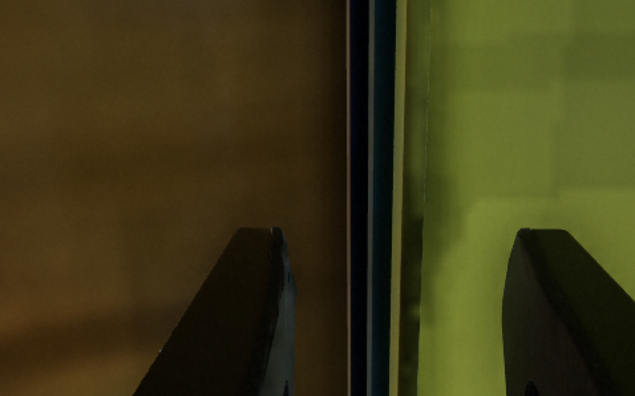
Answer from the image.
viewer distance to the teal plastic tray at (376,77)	89 millimetres
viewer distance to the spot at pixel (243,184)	115 millimetres
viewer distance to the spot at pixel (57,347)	116 millimetres
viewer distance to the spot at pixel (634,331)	66 millimetres
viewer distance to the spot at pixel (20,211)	107 millimetres
